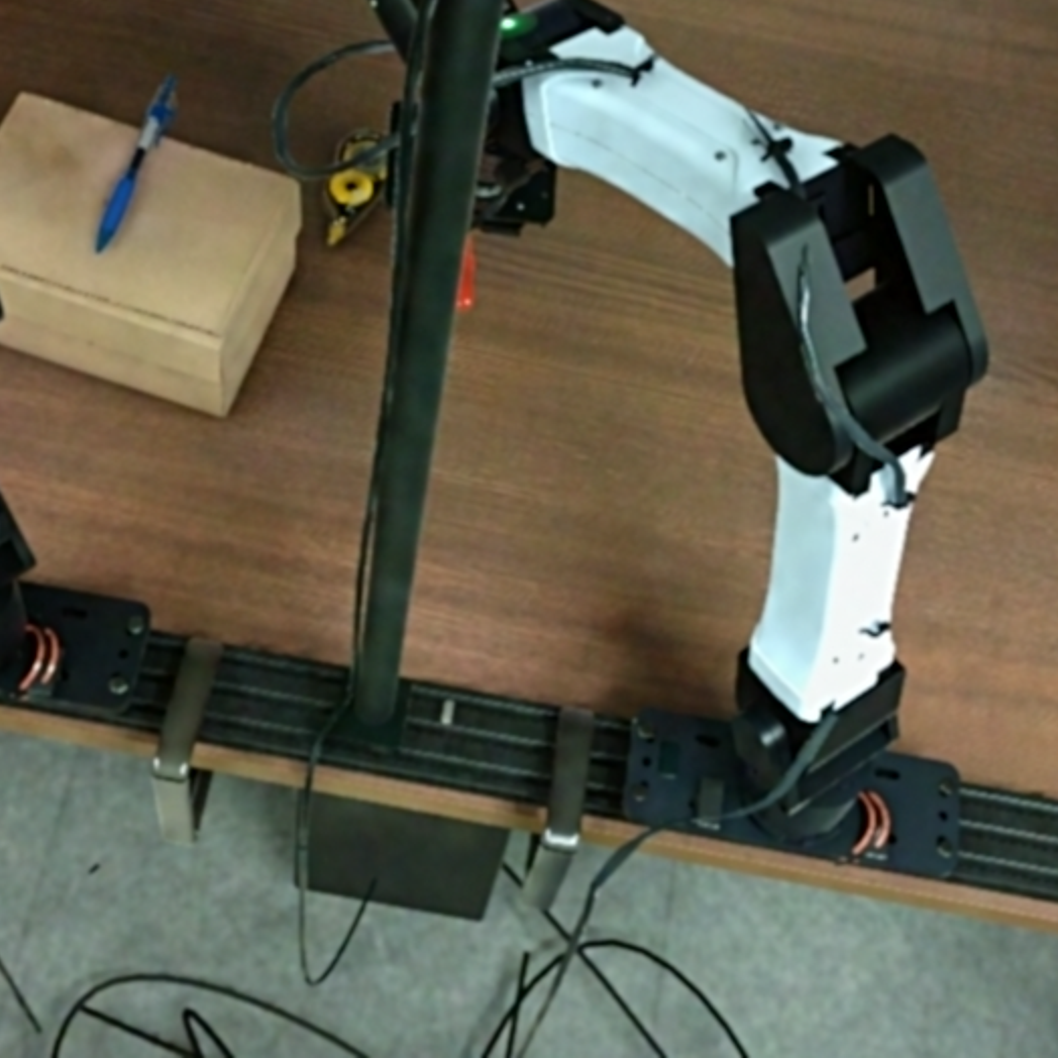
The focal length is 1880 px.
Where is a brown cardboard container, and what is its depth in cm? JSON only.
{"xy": [217, 225], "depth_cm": 120.8}
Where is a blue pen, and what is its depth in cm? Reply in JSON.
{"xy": [114, 219], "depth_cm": 118.8}
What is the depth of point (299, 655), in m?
1.173
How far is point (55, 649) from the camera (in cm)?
110.2
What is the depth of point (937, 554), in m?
1.260
